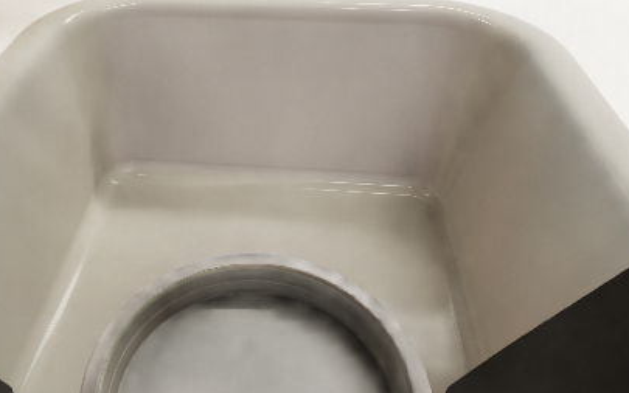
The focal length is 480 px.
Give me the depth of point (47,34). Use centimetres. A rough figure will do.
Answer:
15 centimetres from the camera.
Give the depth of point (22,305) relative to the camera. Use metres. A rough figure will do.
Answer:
I'd say 0.13 metres.
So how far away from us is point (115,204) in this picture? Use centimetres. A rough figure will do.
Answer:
It's 19 centimetres away.
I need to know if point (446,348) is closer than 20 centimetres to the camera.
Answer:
Yes.
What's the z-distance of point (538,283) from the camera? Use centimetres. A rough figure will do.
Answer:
I'd estimate 14 centimetres.
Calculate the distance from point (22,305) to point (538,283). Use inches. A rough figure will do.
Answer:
I'd say 6 inches.
